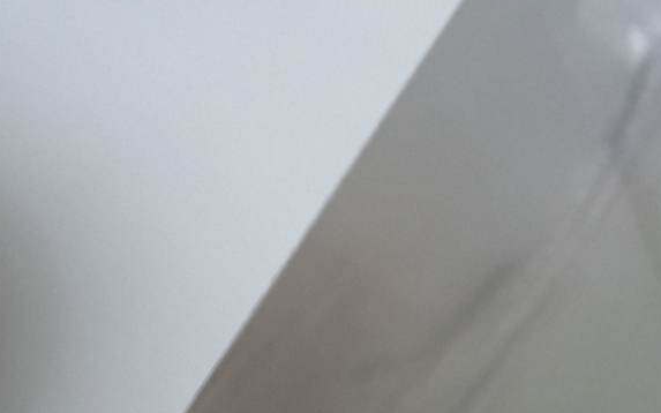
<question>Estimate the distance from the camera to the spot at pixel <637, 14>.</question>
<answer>About 5.0 feet.</answer>
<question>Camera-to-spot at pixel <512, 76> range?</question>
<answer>About 5.0 feet.</answer>
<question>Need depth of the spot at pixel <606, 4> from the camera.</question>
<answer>About 5.0 feet.</answer>
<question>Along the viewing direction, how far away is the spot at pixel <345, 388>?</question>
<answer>About 4.7 feet.</answer>
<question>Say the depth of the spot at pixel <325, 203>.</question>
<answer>About 4.9 feet.</answer>
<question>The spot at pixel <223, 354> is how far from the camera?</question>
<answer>About 4.7 feet.</answer>
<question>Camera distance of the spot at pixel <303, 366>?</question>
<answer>About 4.7 feet.</answer>
